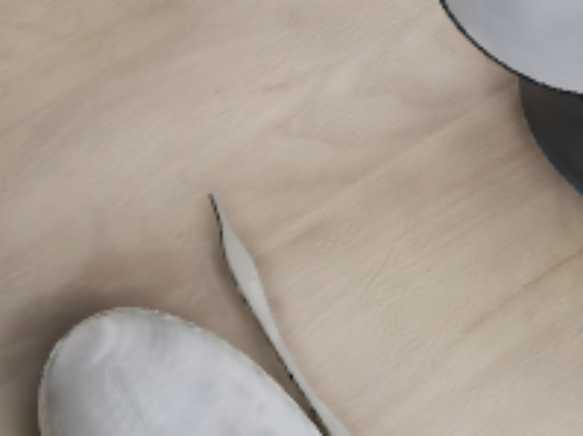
<question>i need the depth for the surface at (543, 428)
Options: 926 millimetres | 659 millimetres</question>
<answer>926 millimetres</answer>
<question>how far away is the surface at (133, 68) from the camera in this shot
Options: 934 millimetres | 631 millimetres | 427 millimetres</question>
<answer>934 millimetres</answer>
<question>Depth estimate for the surface at (259, 411), please.
Options: 1283 millimetres | 1890 millimetres | 870 millimetres | 2785 millimetres</question>
<answer>870 millimetres</answer>
<question>distance from camera to the surface at (45, 364)?
Options: 890 millimetres | 261 millimetres | 482 millimetres</question>
<answer>890 millimetres</answer>
<question>Say how far the surface at (543, 428) is from the surface at (39, 340).
Options: 362 millimetres | 51 millimetres | 188 millimetres | 98 millimetres</question>
<answer>188 millimetres</answer>
